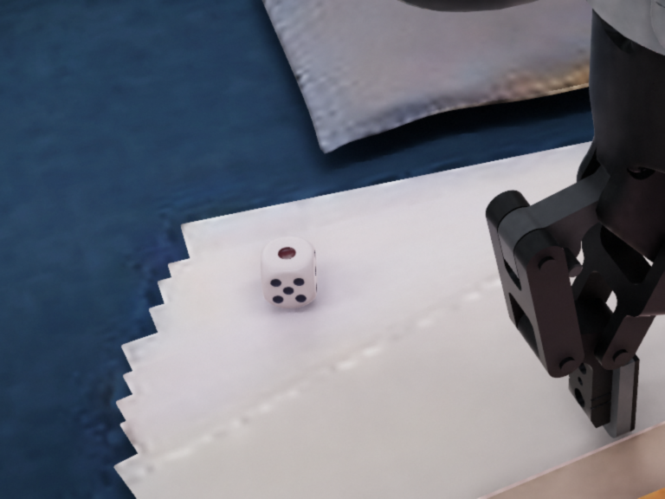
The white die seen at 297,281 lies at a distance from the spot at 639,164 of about 17.2 cm.
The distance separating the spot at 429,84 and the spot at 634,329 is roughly 18.5 cm.
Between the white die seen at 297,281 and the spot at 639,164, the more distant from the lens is the white die seen at 297,281.
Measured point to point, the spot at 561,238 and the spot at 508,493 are 9.7 cm apart.
